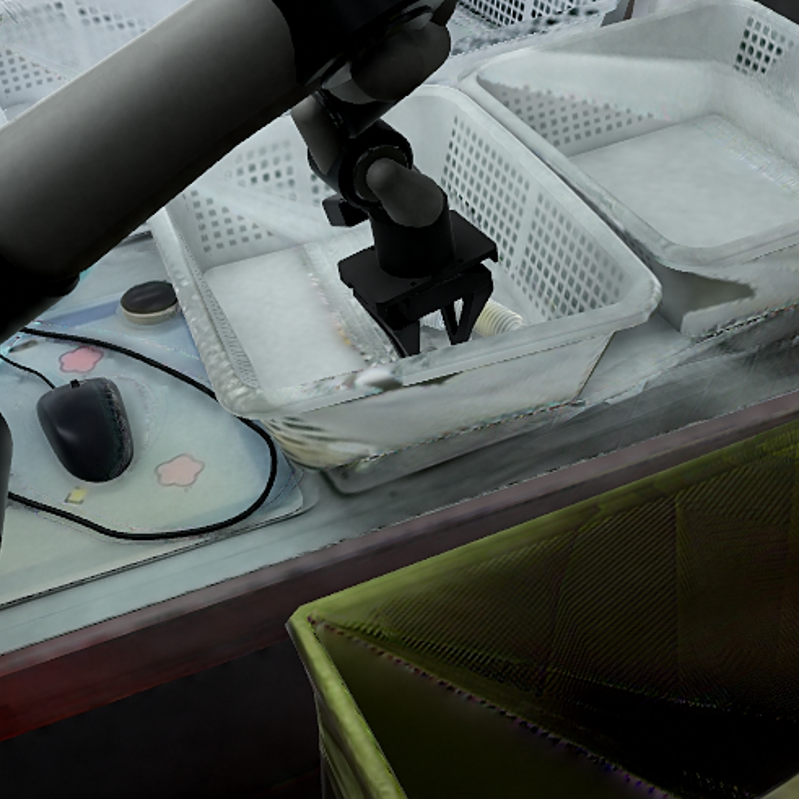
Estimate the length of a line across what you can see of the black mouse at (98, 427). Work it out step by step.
Physical size: about 6.1 cm
Endpoints: (49, 444), (128, 417)
Size in the image = sqrt((128 - 49)^2 + (444 - 417)^2) = 83 px
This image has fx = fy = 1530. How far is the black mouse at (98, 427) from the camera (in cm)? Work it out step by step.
Distance = focal length * physical size / size in the image = 1530 * 6.1 / 83 = 112.4 cm
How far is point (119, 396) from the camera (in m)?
1.170
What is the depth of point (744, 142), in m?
1.455
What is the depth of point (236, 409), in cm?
101.8
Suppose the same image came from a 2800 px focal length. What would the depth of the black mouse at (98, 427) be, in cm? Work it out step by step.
Distance = focal length * physical size / size in the image = 2800 * 6.1 / 83 = 205.8 cm
